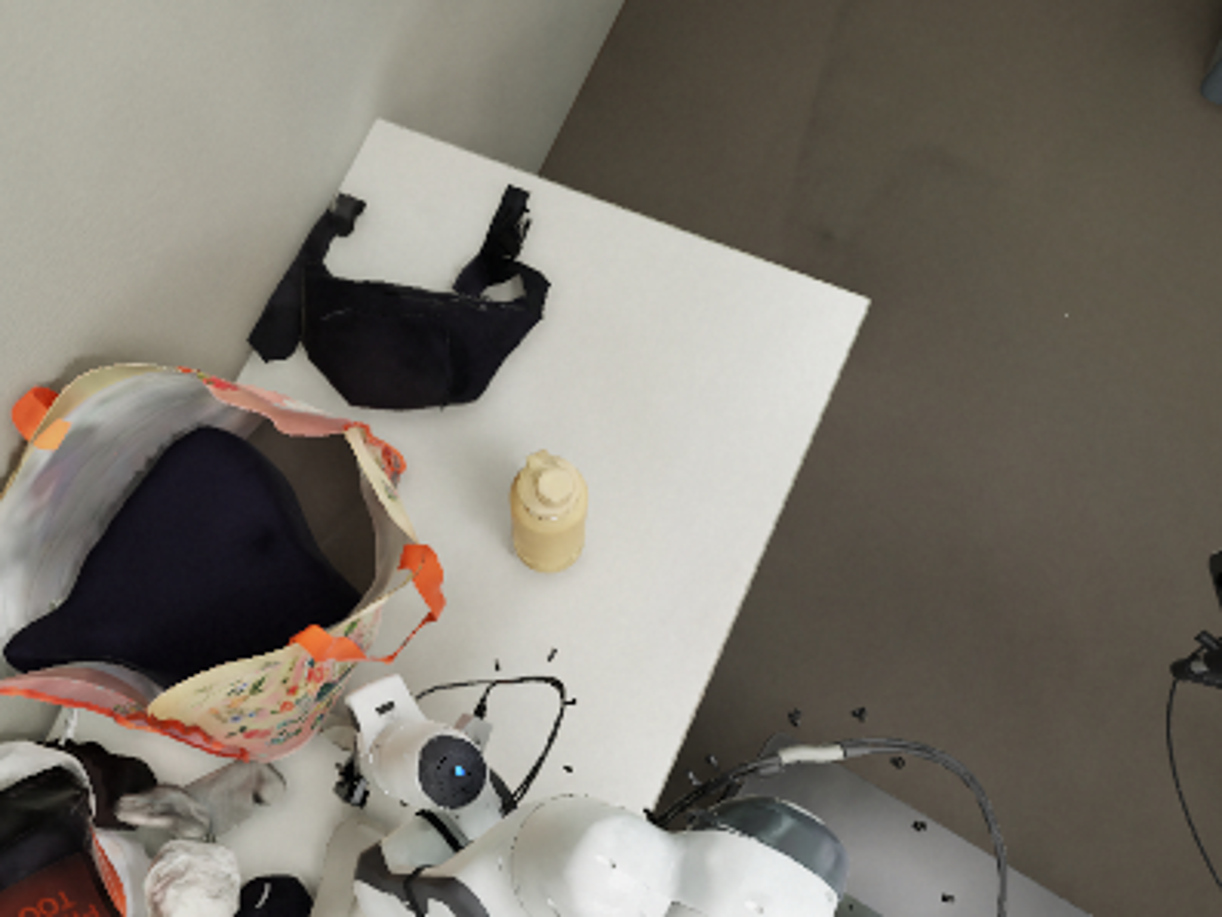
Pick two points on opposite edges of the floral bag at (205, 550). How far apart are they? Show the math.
Actual size: about 35.4 cm
Edge pixels: (159, 731), (248, 385)
Apparent size = sqrt((248 - 159)^2 + (731 - 385)^2) = 357 px
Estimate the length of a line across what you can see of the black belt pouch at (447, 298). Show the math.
Actual size: about 39.0 cm
Edge pixels: (265, 305), (547, 295)
Apparent size = sqrt((547 - 265)^2 + (305 - 295)^2) = 282 px
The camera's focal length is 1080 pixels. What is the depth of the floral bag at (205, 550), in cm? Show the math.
Depth = focal length * actual size / apparent size = 1080 * 35.4 / 357 = 107.1 cm
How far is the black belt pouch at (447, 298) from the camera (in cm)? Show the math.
Depth = focal length * actual size / apparent size = 1080 * 39.0 / 282 = 149.4 cm
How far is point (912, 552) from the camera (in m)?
2.330
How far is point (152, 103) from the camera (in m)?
1.079
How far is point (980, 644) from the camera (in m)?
2.279
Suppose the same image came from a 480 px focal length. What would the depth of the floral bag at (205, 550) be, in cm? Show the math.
Depth = focal length * actual size / apparent size = 480 * 35.4 / 357 = 47.6 cm
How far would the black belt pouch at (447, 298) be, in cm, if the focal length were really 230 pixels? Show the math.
Depth = focal length * actual size / apparent size = 230 * 39.0 / 282 = 31.8 cm
